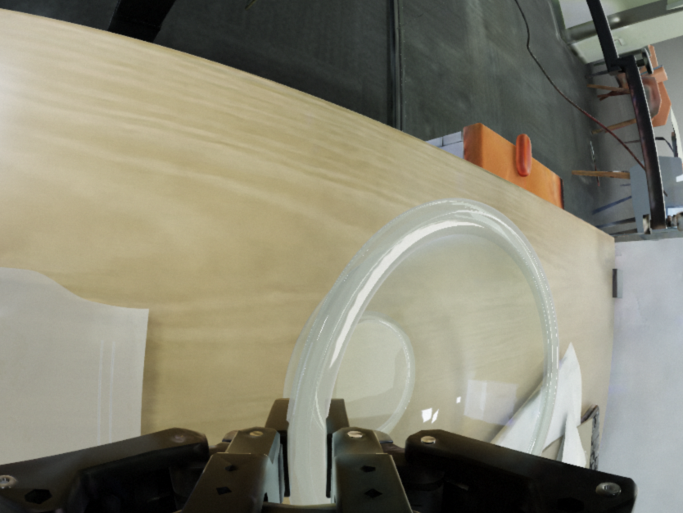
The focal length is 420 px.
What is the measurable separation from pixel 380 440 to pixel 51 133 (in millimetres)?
170

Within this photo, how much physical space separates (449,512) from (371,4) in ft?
5.069

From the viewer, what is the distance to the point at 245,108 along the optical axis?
0.201 metres

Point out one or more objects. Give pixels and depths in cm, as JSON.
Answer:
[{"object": "crumpled white sheet", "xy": [571, 447], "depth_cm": 37.3}]

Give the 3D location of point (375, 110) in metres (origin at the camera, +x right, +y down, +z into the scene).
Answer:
(0.112, -0.465, 1.277)

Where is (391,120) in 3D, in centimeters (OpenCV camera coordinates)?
(16.8, -44.6, 131.6)

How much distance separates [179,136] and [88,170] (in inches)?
1.82

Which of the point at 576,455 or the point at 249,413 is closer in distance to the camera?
the point at 249,413

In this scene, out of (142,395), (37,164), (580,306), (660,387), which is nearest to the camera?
(37,164)

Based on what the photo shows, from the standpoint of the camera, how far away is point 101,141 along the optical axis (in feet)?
0.507

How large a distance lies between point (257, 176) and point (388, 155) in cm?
9.9

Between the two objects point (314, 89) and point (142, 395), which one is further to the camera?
point (314, 89)

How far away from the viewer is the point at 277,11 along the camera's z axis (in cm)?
104.7

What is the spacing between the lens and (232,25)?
95.6cm

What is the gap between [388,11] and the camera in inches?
53.43

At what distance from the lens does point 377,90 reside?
4.231 ft

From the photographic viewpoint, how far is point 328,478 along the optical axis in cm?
10.9

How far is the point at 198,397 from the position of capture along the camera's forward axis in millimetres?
180
